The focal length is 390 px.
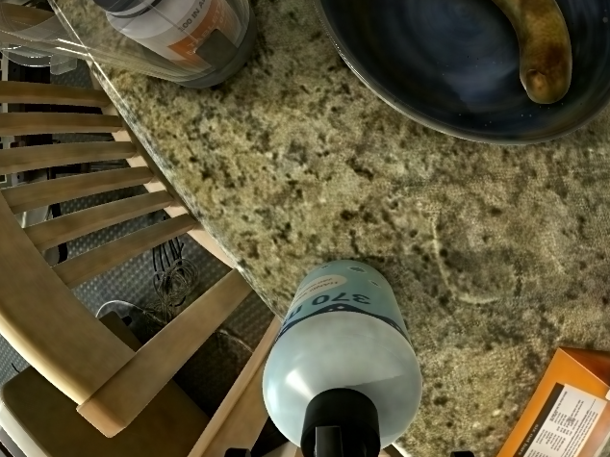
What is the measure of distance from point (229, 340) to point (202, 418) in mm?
308

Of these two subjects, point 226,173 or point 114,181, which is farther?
point 114,181

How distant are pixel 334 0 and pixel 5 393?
1026mm

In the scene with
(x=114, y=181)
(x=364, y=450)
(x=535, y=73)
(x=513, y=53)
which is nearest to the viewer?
(x=364, y=450)

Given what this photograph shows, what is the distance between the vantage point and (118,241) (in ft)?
1.18

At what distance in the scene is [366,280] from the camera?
203 millimetres

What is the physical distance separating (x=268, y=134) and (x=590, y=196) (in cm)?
22.8

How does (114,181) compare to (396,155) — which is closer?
(396,155)

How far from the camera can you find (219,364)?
4.422 feet

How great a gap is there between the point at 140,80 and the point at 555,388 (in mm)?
383

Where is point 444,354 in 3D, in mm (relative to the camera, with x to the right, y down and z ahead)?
(98, 88, 251)

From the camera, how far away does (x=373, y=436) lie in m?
0.11

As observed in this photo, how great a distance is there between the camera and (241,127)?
24.6cm

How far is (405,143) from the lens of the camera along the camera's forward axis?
236 millimetres

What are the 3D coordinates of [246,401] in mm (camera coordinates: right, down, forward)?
(-53, 148, 311)

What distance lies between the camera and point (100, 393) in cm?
21.9

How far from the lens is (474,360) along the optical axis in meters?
0.25
